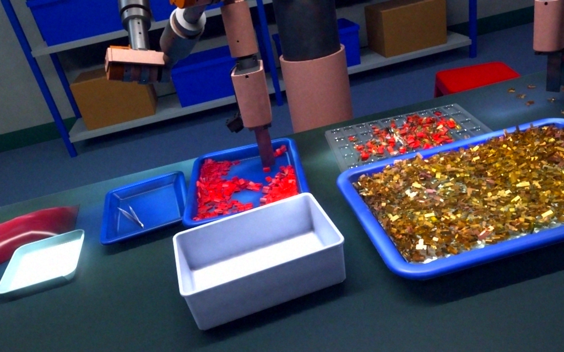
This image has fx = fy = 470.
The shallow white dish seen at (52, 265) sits 69.8 cm from the camera.
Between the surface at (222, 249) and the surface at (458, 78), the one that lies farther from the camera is the surface at (458, 78).
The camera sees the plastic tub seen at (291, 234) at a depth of 64.1 cm.
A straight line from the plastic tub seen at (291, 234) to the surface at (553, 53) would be 55.3 cm long.
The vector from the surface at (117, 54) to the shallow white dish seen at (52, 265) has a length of 41.7 cm.
